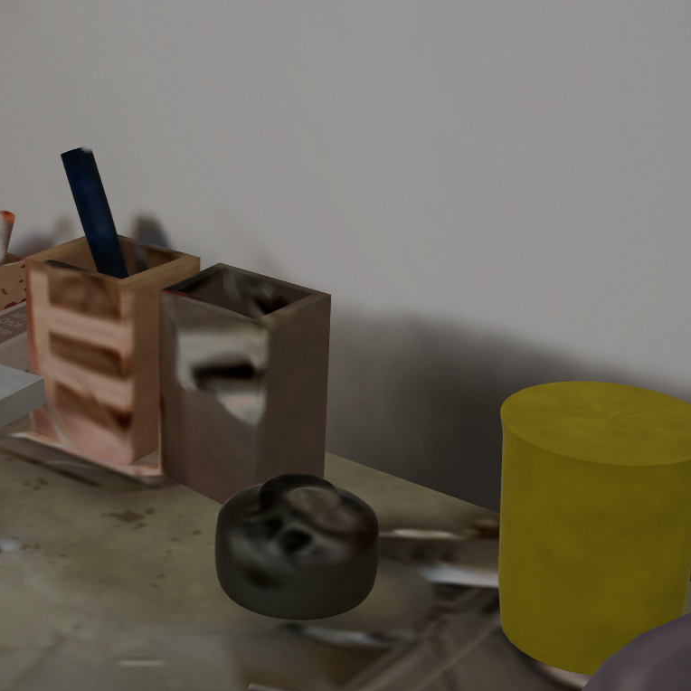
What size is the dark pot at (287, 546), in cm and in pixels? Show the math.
Actual size ≈ 9.0 cm
Edge pixels: (214, 547), (379, 547)
Size in the image = 379 - 214 = 165 px
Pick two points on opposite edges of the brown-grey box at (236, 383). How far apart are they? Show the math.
Actual size ≈ 10.6 cm
Edge pixels: (159, 383), (327, 384)
Size in the image = sqrt((327 - 159)^2 + (384 - 383)^2) = 168 px
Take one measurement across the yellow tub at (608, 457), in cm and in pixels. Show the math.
Actual size ≈ 15.2 cm
Edge pixels: (560, 669), (617, 383)
Size in the image = sqrt((617 - 560)^2 + (669 - 383)^2) = 292 px
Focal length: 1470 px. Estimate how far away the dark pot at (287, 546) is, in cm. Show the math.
Distance from the camera = focal length * actual size / size in the image = 1470 * 9.0 / 165 = 80.2 cm
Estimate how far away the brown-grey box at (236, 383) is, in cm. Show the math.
Distance from the camera = focal length * actual size / size in the image = 1470 * 10.6 / 168 = 92.8 cm
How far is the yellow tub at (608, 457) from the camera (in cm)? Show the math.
Distance from the camera = focal length * actual size / size in the image = 1470 * 15.2 / 292 = 76.5 cm
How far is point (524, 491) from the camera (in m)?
0.727
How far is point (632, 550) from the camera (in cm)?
70.9
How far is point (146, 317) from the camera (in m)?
0.948
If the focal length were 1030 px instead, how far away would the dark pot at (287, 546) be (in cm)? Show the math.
Distance from the camera = focal length * actual size / size in the image = 1030 * 9.0 / 165 = 56.2 cm
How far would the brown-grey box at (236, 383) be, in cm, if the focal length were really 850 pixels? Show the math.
Distance from the camera = focal length * actual size / size in the image = 850 * 10.6 / 168 = 53.6 cm
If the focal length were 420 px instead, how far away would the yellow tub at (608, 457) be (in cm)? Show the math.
Distance from the camera = focal length * actual size / size in the image = 420 * 15.2 / 292 = 21.9 cm
